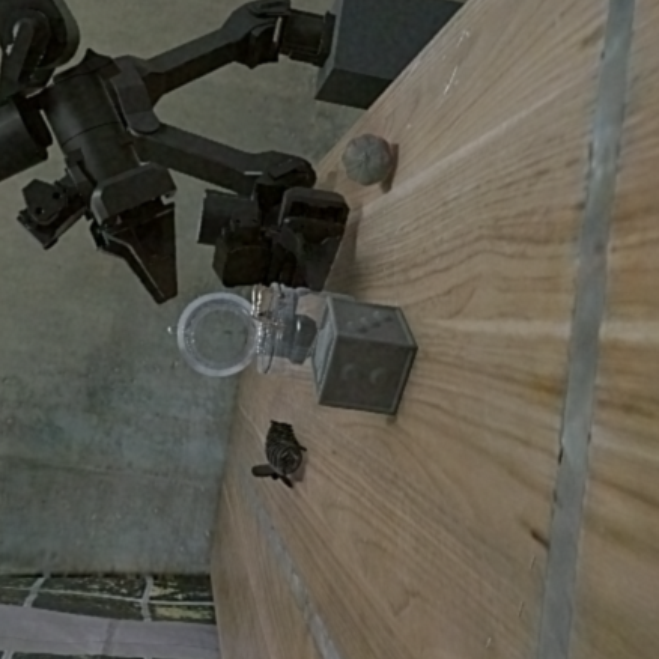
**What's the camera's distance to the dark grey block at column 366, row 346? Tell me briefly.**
Looks like 452 mm.

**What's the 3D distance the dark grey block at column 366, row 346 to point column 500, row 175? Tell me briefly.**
roughly 141 mm

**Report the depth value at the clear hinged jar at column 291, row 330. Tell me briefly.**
Close to 586 mm.

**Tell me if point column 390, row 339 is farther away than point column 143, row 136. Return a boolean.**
False

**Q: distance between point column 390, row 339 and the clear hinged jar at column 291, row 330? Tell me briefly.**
Best guess: 146 mm.

